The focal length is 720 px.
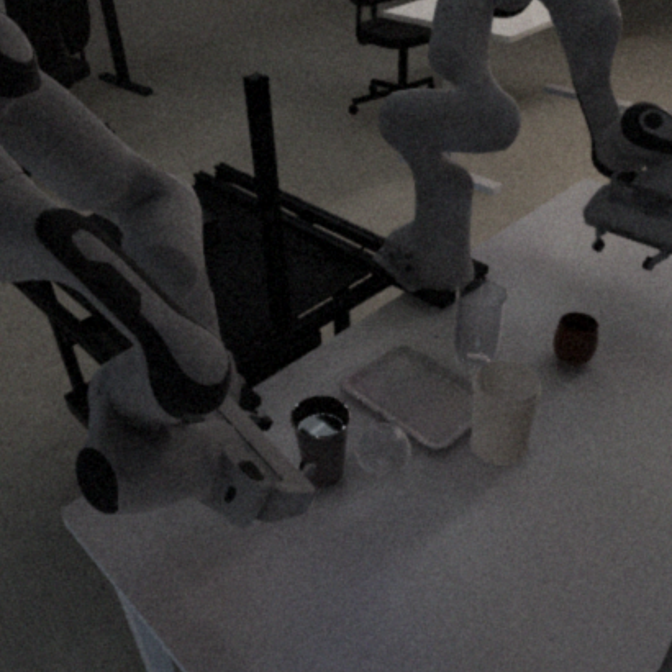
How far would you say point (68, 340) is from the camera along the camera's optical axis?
150.3 centimetres

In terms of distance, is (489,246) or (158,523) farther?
(489,246)

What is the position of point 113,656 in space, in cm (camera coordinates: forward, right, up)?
(170.5, -52.8, -75.9)

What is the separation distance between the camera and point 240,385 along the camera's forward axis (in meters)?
1.238

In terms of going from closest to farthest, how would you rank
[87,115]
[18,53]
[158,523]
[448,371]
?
[18,53] < [87,115] < [158,523] < [448,371]

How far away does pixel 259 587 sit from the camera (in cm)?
99.1

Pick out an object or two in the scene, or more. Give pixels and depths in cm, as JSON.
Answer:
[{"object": "clear dome", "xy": [379, 446], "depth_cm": 111.7}, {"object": "clear container", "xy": [484, 326], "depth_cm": 124.2}, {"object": "dark grey metal cup", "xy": [323, 422], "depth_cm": 110.2}, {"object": "brown cup", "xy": [571, 353], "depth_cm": 129.2}, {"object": "white tray", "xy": [426, 397], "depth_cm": 127.2}, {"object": "plastic cup", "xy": [497, 423], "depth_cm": 109.2}]

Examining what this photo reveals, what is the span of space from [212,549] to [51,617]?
999 millimetres

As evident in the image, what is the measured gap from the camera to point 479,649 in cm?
91.5

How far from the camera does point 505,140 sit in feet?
4.199

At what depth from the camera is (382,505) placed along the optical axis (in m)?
1.094

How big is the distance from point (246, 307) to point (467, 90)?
0.623m

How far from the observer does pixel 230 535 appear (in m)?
1.061

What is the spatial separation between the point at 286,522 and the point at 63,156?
0.598 m

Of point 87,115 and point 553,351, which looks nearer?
point 87,115

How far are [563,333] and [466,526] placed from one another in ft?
1.375

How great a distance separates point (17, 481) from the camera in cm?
214.3

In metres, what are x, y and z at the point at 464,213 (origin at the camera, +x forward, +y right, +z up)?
(1.402, 0.247, 0.236)
